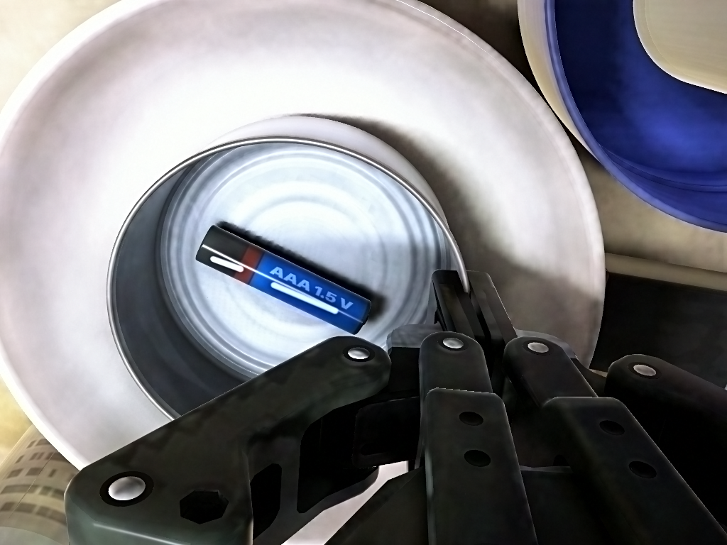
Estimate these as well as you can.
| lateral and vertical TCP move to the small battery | 42 millimeters to the left, 4 millimeters up |
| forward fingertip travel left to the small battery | 9 millimeters |
